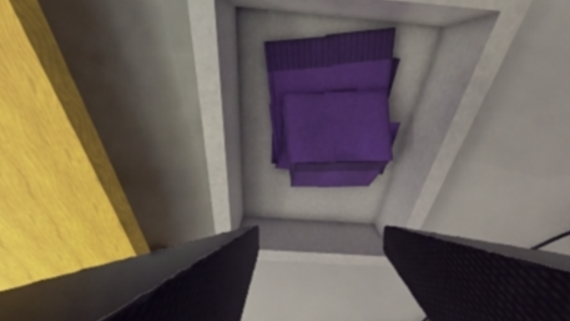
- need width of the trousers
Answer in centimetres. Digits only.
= 15.2
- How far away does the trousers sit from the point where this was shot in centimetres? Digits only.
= 24.1
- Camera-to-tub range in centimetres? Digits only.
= 23.2
